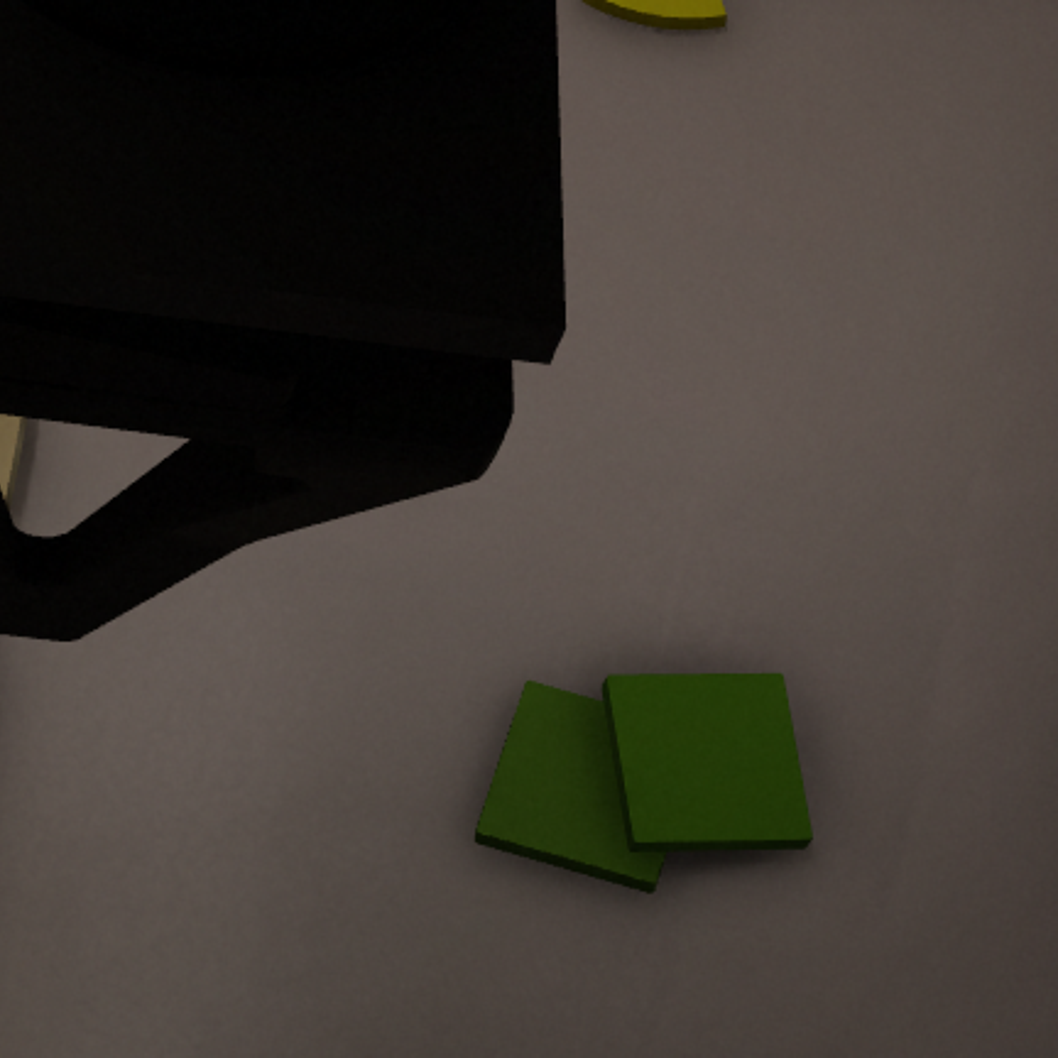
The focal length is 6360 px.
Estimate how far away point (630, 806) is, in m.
0.828
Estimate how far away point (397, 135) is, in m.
0.565
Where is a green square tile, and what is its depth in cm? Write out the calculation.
Position in the image: (738, 735)
Edge pixels: (614, 763), (797, 759)
Size in pixels = sqrt((797 - 614)**2 + (763 - 759)**2) = 183 px
Actual size ~ 2.5 cm
Depth = focal length * actual size / size in pixels = 6360 * 2.5 / 183 = 86.9 cm
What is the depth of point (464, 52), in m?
0.572
